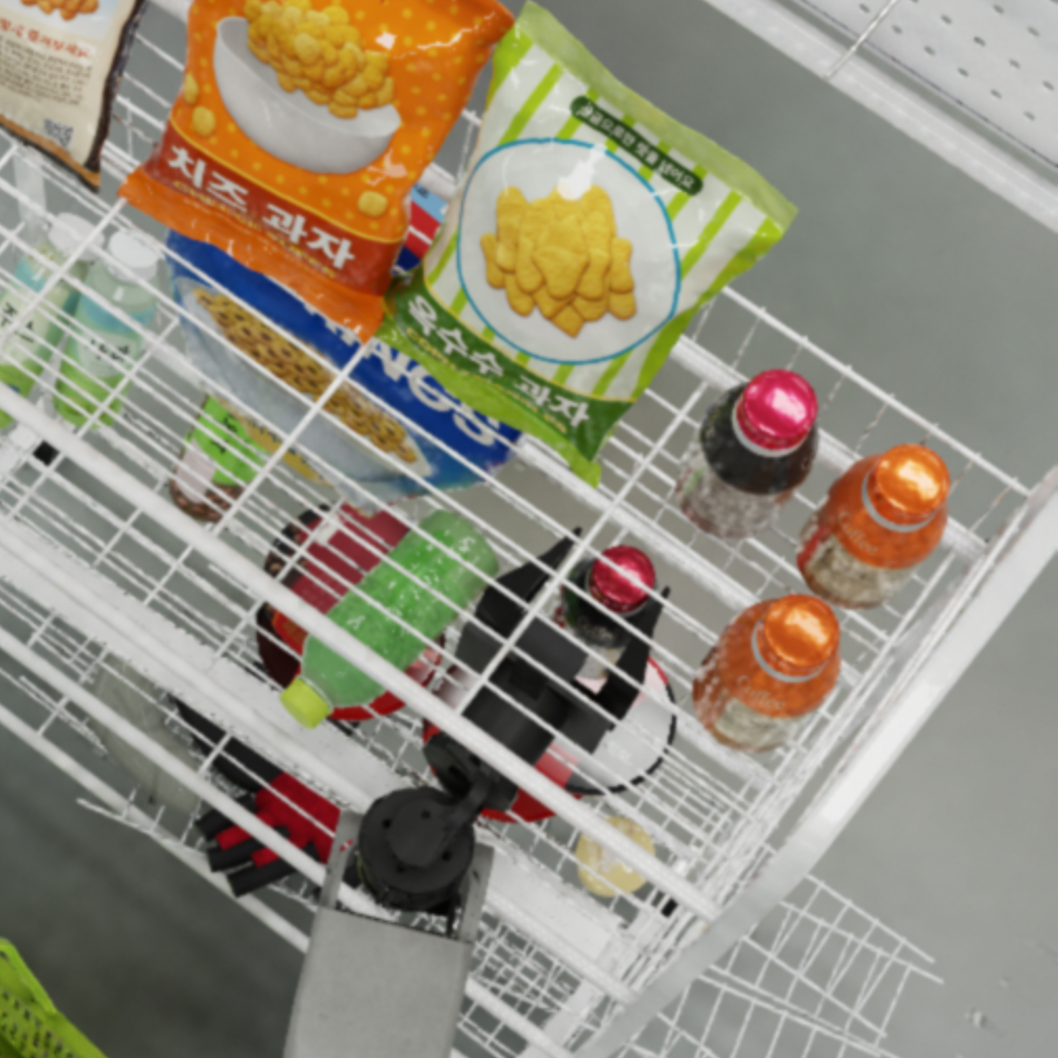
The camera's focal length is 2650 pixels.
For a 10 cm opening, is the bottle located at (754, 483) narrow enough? yes
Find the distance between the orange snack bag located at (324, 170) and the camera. around 139 cm
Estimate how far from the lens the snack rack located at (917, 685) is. around 120 cm
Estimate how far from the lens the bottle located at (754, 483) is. around 135 cm
